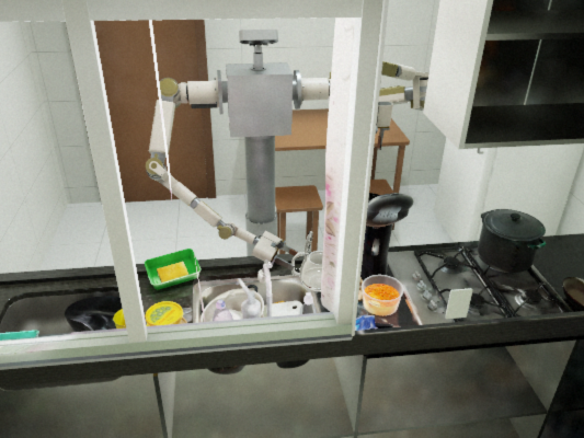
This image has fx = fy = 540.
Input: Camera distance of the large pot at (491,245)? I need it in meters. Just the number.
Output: 2.19
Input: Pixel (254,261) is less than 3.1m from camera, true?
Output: Yep.
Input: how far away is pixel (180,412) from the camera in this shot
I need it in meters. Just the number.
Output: 2.24
